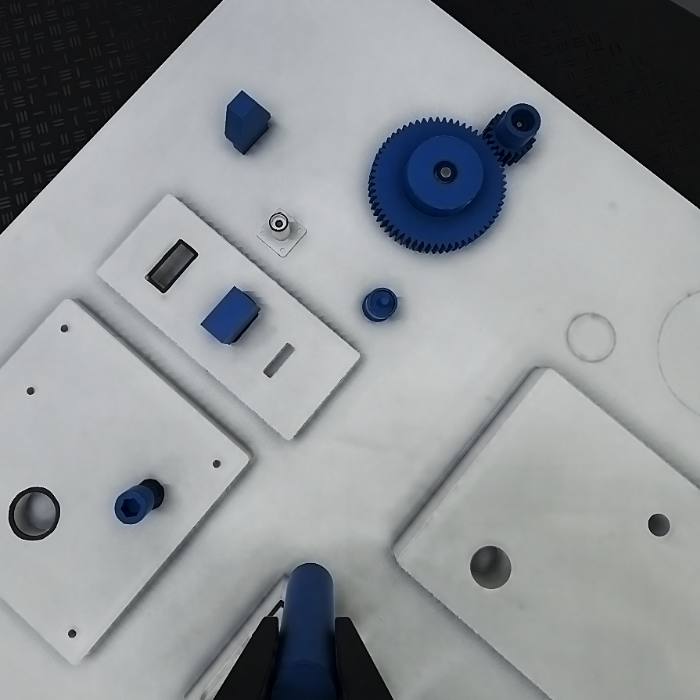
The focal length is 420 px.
In the photo, the large blue gear located at (418, 220) is found to the right of the gripper.
The horizontal offset in the image from the tool tip to the small blue gear located at (508, 143) is nine centimetres right.
Seen from the wrist camera, the small blue block located at (239, 129) is offset from the fingertips by three centimetres left.
Distance from the fingertips to the small blue cylinder located at (136, 504): nine centimetres.
